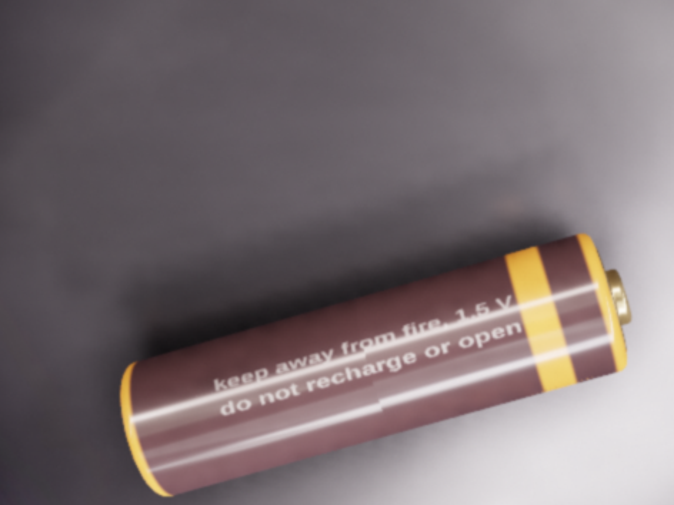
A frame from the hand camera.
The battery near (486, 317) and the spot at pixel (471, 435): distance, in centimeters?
2.5
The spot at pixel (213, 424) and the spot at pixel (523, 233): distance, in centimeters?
3.7
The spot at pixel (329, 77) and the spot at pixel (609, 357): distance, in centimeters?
3.9
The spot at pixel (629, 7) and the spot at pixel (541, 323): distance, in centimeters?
3.2
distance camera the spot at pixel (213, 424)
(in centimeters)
12.7
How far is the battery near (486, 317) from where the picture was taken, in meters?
0.123
